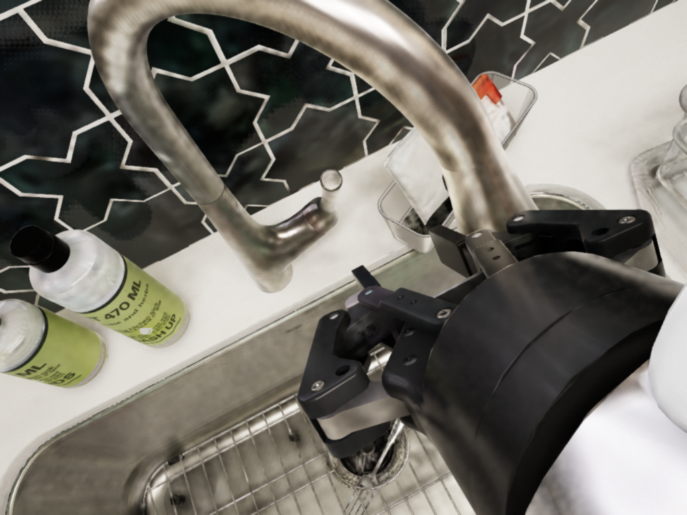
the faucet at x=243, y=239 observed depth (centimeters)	43
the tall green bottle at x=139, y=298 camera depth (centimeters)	43
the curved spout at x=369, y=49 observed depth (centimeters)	17
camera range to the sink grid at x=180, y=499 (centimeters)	66
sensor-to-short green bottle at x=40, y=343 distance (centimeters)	43
